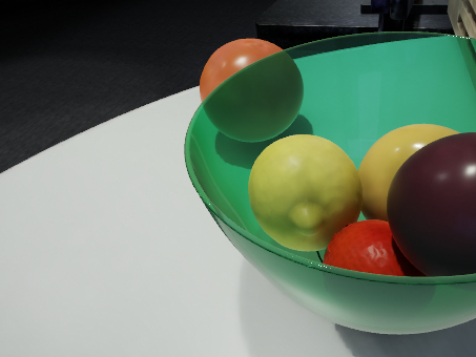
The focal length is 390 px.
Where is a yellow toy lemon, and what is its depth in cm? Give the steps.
Pixel: (290, 194)
Opposite edges: (261, 226), (347, 155)
Size in the image = sqrt((347 - 261)^2 + (226 - 155)^2) = 112 px
Physical size: about 5.0 cm
Distance from the camera = focal length * physical size / size in the image = 390 * 5.0 / 112 = 17.4 cm
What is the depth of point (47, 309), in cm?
20.1
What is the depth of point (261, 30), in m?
0.573
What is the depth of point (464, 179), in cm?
11.2
